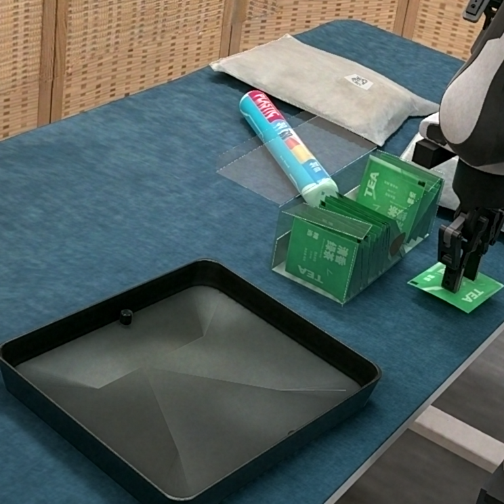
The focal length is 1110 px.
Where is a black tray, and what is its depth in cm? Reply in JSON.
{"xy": [224, 363], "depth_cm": 117.1}
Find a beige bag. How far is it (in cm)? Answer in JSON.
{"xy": [291, 70], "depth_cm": 178.6}
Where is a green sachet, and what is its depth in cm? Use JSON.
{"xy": [434, 277], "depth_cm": 136.0}
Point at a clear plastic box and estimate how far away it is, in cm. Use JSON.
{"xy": [316, 266], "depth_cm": 130.2}
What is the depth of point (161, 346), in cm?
117.2
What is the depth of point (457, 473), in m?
2.19
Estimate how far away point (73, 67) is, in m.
2.14
